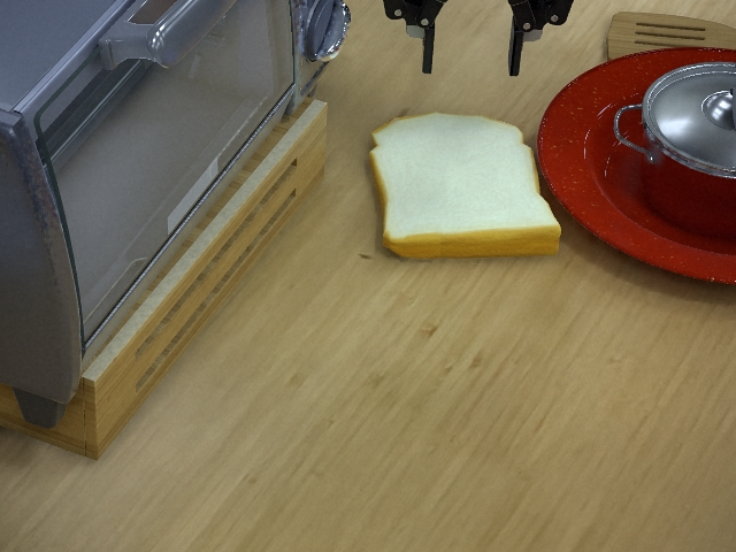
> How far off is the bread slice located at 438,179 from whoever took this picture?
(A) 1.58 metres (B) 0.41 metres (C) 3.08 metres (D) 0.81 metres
(A)
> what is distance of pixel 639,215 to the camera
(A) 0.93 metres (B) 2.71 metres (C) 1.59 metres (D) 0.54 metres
(C)
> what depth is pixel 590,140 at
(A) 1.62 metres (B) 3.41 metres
(A)
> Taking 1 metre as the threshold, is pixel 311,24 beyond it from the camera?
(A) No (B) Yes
(B)
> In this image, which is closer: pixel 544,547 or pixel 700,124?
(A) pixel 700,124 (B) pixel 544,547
(B)
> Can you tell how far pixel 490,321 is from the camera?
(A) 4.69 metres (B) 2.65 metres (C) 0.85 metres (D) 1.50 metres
(D)
